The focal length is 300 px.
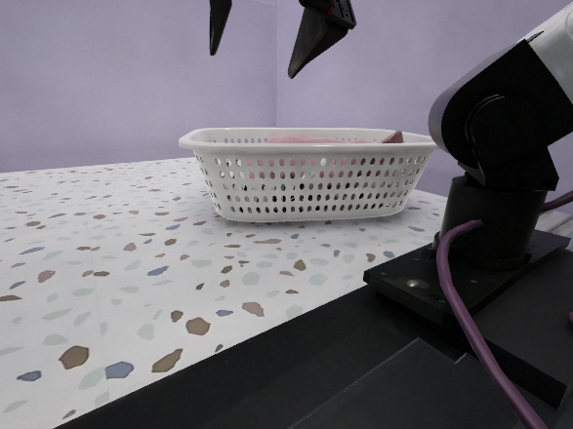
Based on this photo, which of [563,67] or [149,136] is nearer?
[563,67]

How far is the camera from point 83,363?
0.176 metres

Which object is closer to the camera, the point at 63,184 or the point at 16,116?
the point at 63,184

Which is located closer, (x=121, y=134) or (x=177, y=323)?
(x=177, y=323)

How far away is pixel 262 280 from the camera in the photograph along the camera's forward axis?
0.851ft

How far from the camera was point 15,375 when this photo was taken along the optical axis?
0.167m

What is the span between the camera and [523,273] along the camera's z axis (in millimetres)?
225

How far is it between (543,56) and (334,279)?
0.205 meters

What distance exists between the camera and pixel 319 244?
0.328 meters

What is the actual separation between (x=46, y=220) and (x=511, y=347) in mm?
482

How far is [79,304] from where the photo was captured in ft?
0.739

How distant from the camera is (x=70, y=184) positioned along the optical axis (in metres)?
0.543

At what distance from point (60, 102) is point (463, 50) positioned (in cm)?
81.1

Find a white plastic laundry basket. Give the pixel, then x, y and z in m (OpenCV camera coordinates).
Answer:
[208, 164], at (-0.088, -0.057, 0.335)

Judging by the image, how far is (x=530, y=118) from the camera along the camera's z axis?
170 millimetres

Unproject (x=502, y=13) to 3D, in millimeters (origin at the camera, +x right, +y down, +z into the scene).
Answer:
(323, -303, 439)

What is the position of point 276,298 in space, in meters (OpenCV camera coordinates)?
(-0.008, 0.066, 0.235)

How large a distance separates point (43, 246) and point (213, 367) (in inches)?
10.37
